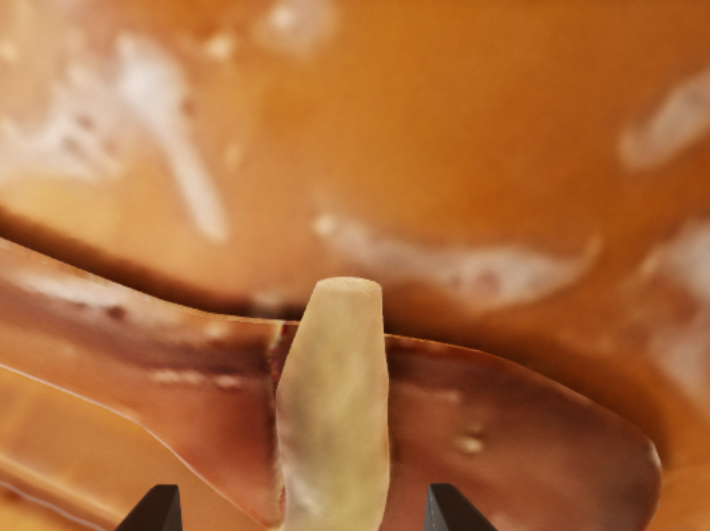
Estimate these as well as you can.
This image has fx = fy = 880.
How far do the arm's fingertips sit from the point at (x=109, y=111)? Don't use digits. Fifty-five millimetres.
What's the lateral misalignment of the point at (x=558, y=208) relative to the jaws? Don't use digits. Thirty millimetres right.
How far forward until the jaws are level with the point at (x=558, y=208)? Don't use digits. Eleven millimetres.
